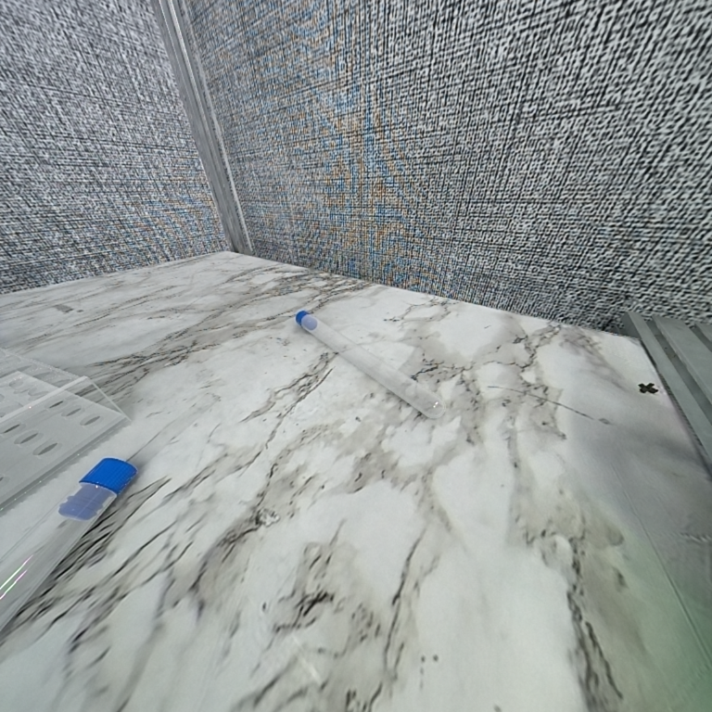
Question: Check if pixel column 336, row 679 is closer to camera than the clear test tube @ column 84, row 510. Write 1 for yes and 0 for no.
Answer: 1

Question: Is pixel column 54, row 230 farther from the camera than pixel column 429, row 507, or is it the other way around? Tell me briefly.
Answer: Pixel column 54, row 230.

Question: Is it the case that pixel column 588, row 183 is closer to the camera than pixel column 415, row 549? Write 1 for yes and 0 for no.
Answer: 0

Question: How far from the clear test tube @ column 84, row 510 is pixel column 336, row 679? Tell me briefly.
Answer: About 11.0cm, straight-line.

